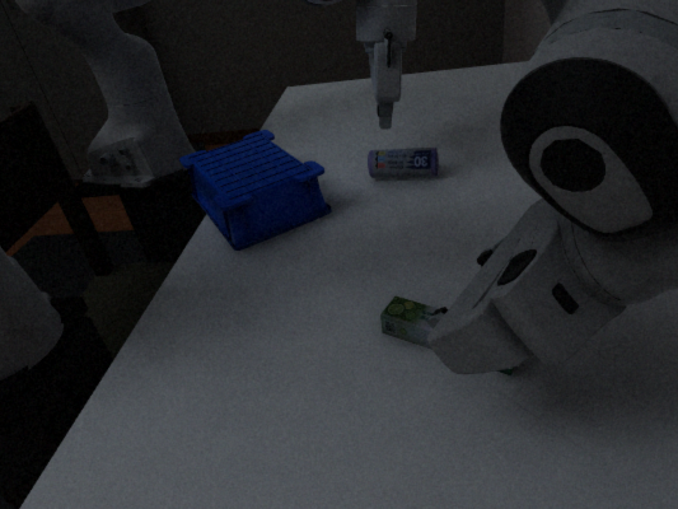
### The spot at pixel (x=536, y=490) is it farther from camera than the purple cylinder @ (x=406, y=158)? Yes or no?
no

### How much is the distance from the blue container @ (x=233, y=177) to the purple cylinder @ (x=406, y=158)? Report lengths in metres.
0.275

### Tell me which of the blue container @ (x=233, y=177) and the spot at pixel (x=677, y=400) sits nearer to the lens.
spot at pixel (x=677, y=400)

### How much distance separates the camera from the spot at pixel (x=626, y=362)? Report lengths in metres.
0.486

